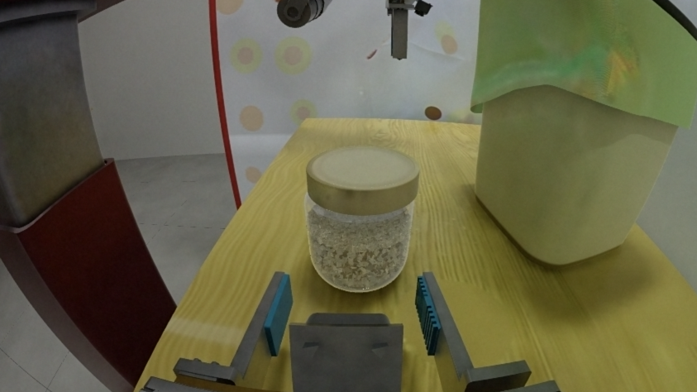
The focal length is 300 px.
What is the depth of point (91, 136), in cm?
20.2
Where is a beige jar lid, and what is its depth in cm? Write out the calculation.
Location: (341, 168)
Endpoints: (306, 180), (419, 180)
Size in the image = 419 - 306 = 113 px
Actual size ≈ 7.6 cm
Depth = focal length * actual size / size in the image = 300 * 7.6 / 113 = 20.2 cm
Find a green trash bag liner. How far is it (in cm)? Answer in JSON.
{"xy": [621, 37], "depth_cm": 12.4}
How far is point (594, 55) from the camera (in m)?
0.140
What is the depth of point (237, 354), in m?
0.107
